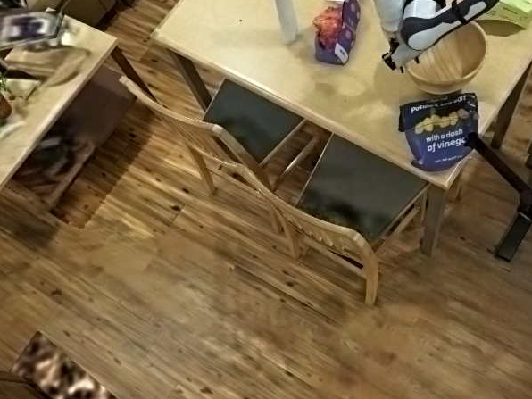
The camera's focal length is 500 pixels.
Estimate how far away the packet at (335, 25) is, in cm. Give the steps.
True size ≈ 15.8 cm
Edge pixels: (312, 21), (355, 29)
Size in the image = √((355 − 312)² + (29 − 21)²) = 44 px
Distance from the camera = focal length × true size / size in the image = 500 × 15.8 / 44 = 179.5 cm
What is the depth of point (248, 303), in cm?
237.8
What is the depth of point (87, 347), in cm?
242.2
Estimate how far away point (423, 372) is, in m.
2.173
